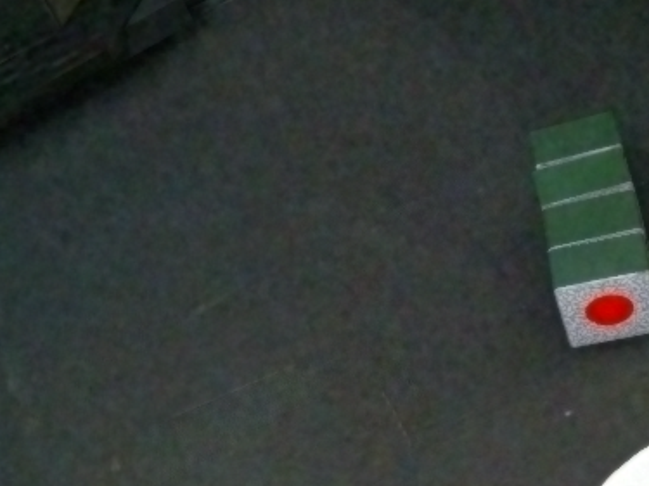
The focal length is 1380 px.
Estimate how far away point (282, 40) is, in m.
0.752
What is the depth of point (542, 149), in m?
0.576
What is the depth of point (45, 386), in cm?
63.2
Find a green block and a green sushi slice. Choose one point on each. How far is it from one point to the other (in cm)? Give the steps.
Green block: at (604, 281), depth: about 51.8 cm
Green sushi slice: at (610, 179), depth: about 55.1 cm
Offset across the image: about 4.0 cm
Depth offset = 55.1 - 51.8 = 3.3 cm
Straight-line distance = sqrt(offset across the image^2 + depth offset^2) = sqrt(4.0^2 + 3.3^2) = 5.2 cm
